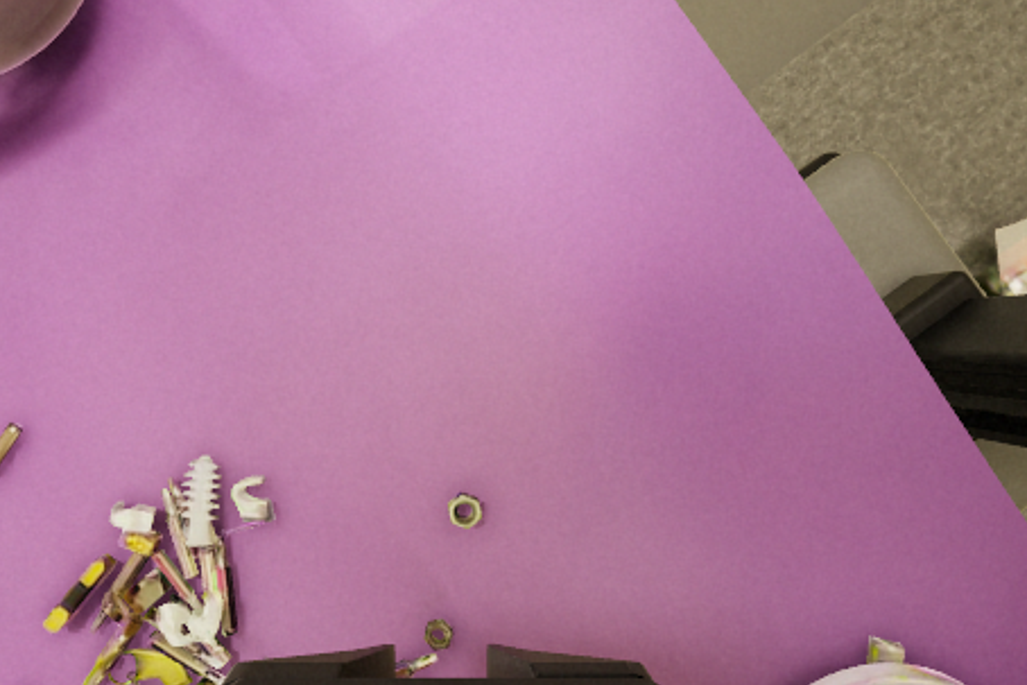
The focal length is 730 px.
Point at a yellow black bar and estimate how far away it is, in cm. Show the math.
Position in the image: (68, 602)
Edges: (49, 630), (110, 555)
Apparent span = √((110 − 49)² + (630 − 555)²) = 97 px
Real span ≈ 2.9 cm
Depth = focal length × real span ÷ apparent span = 730 × 2.9 ÷ 97 = 21.8 cm
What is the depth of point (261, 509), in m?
0.233
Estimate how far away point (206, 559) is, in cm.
23.2
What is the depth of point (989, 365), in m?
0.636
